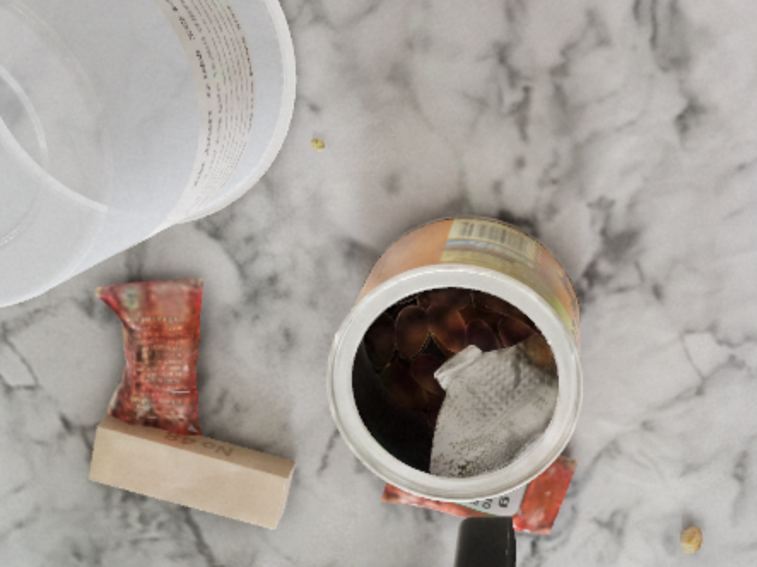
What is the longest measurement of the wooden block located at (188, 461)? Answer: 7.7 cm.
How wide does the wooden block located at (188, 461) measure? Answer: 2.8 cm.
Teleop here, how wide is the orange-brown container located at (451, 301) so I can set the jaws? Answer: 8.4 cm.
